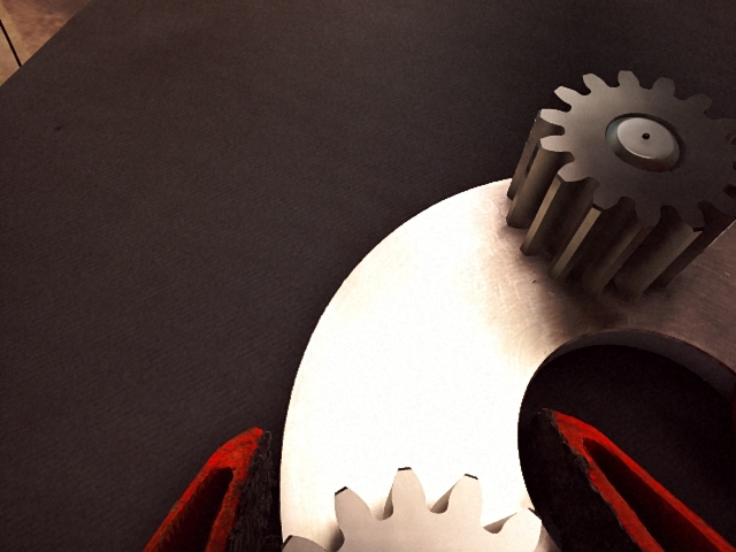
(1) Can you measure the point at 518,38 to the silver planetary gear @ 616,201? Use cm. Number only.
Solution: 10.1
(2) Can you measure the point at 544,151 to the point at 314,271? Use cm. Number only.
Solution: 5.7
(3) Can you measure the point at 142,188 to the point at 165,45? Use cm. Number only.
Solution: 5.9
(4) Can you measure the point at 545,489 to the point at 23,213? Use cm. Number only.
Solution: 13.4
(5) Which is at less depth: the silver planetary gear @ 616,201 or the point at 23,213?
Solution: silver planetary gear @ 616,201
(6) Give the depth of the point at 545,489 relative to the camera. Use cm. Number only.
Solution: 8.7
